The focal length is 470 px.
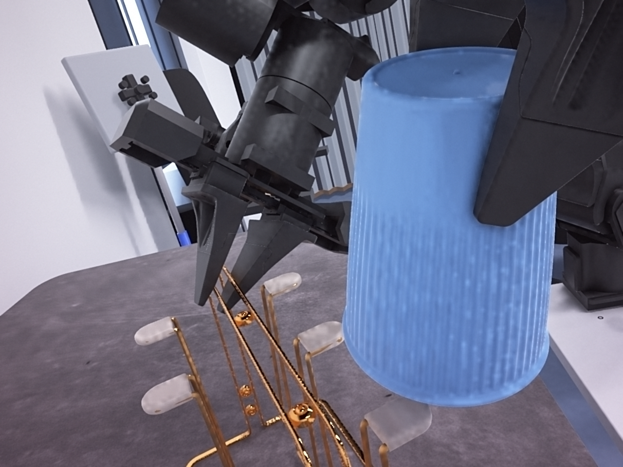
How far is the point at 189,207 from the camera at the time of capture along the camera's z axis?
180.5 centimetres

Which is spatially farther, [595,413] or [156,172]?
[156,172]

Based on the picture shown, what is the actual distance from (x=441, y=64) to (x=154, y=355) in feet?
1.769

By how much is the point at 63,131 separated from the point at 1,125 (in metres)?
0.205

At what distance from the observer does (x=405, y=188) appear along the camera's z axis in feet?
0.457

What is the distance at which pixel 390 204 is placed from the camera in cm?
14.5

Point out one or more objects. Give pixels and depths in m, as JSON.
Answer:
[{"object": "gold cup rack", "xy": [320, 338], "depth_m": 0.274}]

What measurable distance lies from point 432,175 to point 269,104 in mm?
194

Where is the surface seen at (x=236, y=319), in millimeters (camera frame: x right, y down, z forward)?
(-41, 47, 258)

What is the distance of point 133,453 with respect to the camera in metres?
0.439

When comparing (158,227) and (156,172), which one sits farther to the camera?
(158,227)

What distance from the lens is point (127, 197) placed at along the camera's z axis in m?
1.399

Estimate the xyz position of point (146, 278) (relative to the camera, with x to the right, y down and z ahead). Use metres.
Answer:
(-0.295, 0.080, 0.843)

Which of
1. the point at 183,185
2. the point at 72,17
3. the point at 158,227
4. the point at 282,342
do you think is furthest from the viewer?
the point at 183,185

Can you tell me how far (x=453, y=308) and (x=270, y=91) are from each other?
205mm

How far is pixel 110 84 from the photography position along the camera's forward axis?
117.2 cm

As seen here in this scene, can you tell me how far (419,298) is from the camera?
0.154m

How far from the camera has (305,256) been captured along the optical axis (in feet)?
2.493
